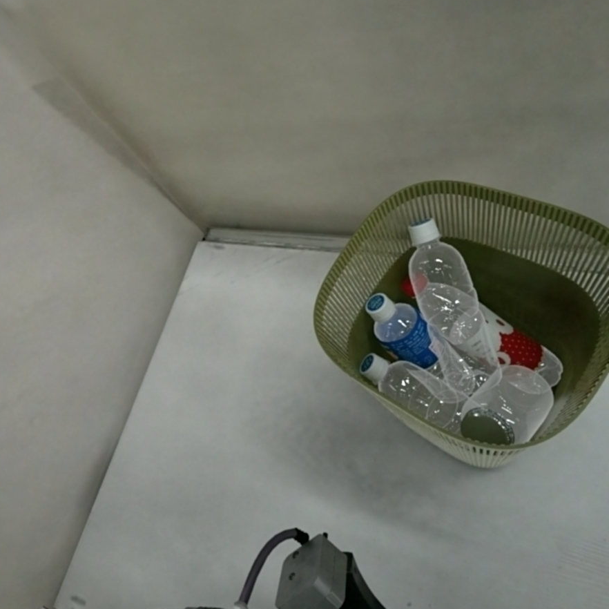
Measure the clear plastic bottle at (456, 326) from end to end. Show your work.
Real size: about 19.2 cm
Opposite edges: (426, 236), (478, 392)
Size in the image = sqrt((478 - 426)^2 + (392 - 236)^2) = 164 px
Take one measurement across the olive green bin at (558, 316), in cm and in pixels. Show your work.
Real size: about 25.3 cm
Opposite edges: (402, 421), (548, 203)
Size in the image = sqrt((548 - 402)^2 + (421 - 203)^2) = 262 px
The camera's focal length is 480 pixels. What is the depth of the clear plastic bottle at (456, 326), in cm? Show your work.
Depth = focal length * real size / size in the image = 480 * 19.2 / 164 = 56.2 cm
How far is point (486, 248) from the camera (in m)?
0.56
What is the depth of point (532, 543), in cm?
57.8
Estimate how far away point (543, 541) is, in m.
0.57
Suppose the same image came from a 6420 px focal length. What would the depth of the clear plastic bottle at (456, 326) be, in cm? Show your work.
Depth = focal length * real size / size in the image = 6420 * 19.2 / 164 = 751.6 cm
